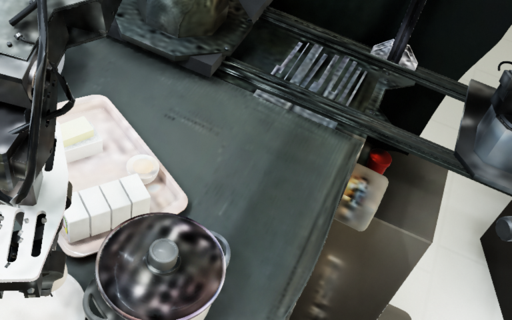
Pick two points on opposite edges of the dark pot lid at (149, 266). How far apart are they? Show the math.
Real size ≈ 12.0 cm
Edge pixels: (95, 266), (226, 266)
Size in the image = 226 - 95 = 131 px
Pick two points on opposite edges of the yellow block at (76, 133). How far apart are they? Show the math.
Real size ≈ 2.8 cm
Edge pixels: (71, 120), (80, 141)
Size in the image = √((80 - 71)² + (141 - 120)²) = 23 px
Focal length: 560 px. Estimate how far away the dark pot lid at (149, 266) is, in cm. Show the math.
Distance = focal length · real size / size in the image = 560 · 12.0 / 131 = 51.3 cm
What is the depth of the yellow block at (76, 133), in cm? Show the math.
Distance = focal length · real size / size in the image = 560 · 2.8 / 23 = 68.2 cm
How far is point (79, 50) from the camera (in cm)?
81.1
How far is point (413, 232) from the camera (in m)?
0.96
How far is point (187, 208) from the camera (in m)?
0.65
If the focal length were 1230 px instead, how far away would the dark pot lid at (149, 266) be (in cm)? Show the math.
Distance = focal length · real size / size in the image = 1230 · 12.0 / 131 = 112.7 cm
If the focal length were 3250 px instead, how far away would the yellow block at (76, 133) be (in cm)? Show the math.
Distance = focal length · real size / size in the image = 3250 · 2.8 / 23 = 395.7 cm
